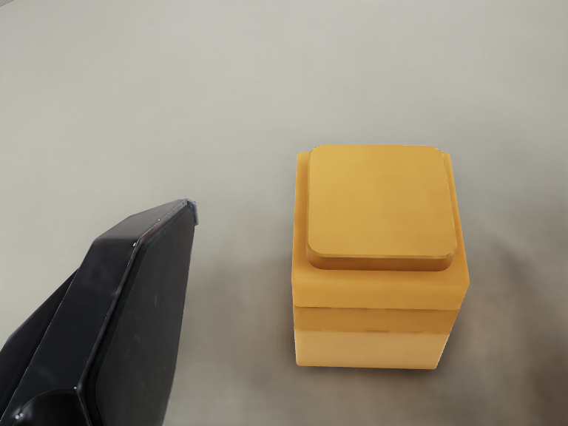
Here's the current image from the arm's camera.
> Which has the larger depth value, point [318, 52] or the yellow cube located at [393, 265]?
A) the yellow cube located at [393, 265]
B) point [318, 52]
B)
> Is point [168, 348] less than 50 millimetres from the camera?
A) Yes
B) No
B)
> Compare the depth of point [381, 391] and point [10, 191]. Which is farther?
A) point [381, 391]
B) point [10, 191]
B)
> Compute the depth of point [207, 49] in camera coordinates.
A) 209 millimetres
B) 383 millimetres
A)
